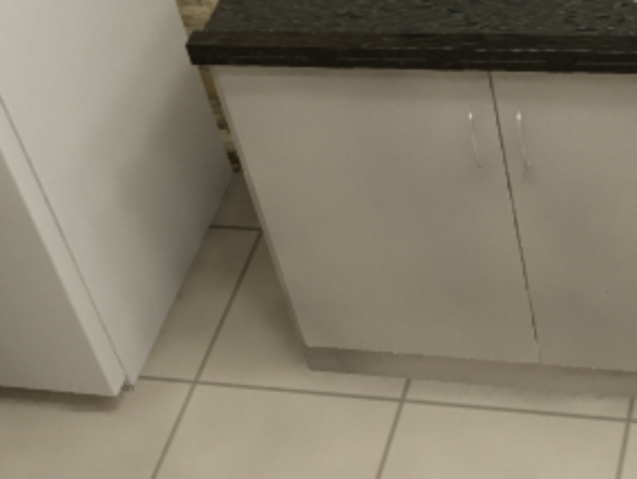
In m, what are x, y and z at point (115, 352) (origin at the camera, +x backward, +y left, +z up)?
(-3.130, 0.409, -0.227)

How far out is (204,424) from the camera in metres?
3.12

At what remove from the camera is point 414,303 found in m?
2.88

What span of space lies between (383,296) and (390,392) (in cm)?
26.5

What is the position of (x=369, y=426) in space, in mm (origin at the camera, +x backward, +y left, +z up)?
(-3019, -102, -366)

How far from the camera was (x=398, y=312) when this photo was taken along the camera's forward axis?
291.3 cm

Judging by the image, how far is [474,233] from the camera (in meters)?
2.70

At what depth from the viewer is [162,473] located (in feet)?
10.01

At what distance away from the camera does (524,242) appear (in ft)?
8.79

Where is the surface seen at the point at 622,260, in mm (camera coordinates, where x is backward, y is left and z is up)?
(-2640, -528, -37)

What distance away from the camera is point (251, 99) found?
261.9 cm

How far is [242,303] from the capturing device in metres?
3.34

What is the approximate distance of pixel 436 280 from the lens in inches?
110.92
